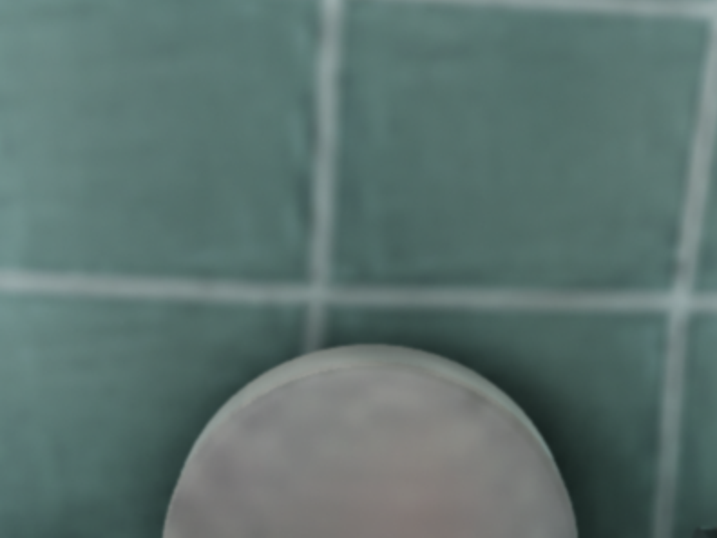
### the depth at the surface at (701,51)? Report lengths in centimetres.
15.7

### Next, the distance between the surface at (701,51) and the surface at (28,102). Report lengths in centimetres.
8.3

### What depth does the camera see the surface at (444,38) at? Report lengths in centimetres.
15.6

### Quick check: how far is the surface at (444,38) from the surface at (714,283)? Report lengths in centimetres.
4.6

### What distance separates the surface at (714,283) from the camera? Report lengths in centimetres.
16.2

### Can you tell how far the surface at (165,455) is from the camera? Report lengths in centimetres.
16.7

